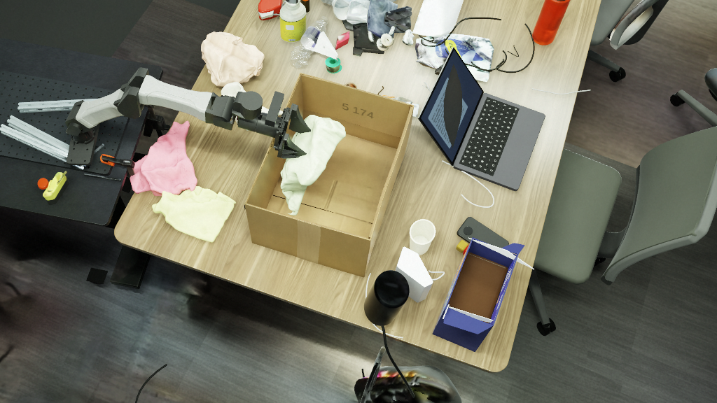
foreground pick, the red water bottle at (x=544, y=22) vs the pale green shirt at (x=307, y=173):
pale green shirt
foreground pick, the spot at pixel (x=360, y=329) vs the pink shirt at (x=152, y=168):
pink shirt at (x=152, y=168)
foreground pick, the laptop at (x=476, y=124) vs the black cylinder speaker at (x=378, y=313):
black cylinder speaker
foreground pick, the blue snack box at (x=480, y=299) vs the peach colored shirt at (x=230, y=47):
blue snack box
